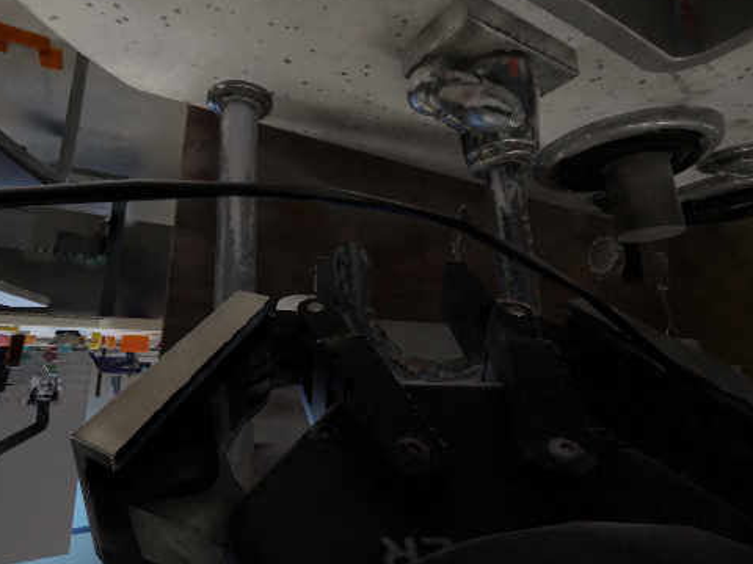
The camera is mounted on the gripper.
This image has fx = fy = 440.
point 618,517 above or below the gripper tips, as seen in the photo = Below
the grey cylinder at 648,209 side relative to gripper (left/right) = Right
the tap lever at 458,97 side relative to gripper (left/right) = Right
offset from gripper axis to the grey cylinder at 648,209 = Right by 22 cm, down by 2 cm
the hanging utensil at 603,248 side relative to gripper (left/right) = Right
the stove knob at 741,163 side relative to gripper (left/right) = Right
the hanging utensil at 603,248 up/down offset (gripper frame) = Down by 8 cm
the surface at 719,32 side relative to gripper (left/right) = Right
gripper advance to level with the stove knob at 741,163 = 22 cm
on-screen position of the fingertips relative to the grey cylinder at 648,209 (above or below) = Below
